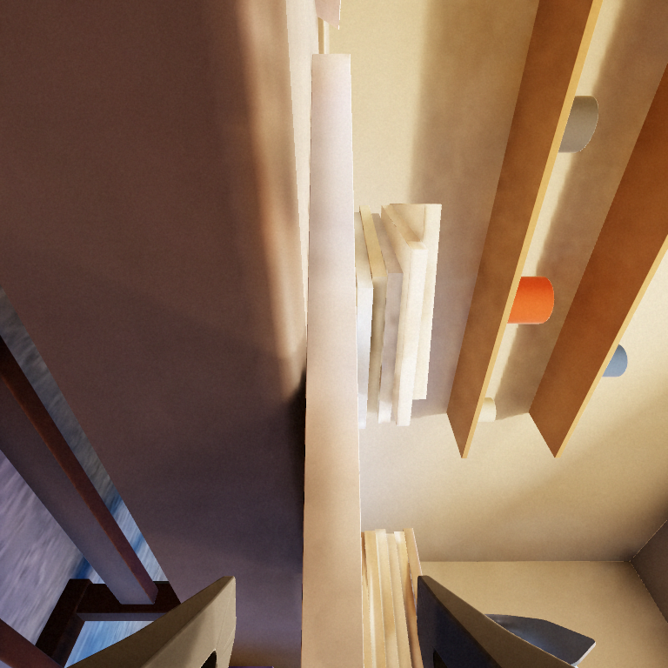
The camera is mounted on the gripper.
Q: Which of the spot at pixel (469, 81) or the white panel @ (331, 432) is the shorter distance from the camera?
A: the white panel @ (331, 432)
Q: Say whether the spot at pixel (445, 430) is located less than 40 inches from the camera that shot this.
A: no
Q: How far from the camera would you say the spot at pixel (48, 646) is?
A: 41.7 inches
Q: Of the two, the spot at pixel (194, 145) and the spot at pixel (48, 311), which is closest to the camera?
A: the spot at pixel (194, 145)
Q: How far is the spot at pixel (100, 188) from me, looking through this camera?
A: 3.7 inches
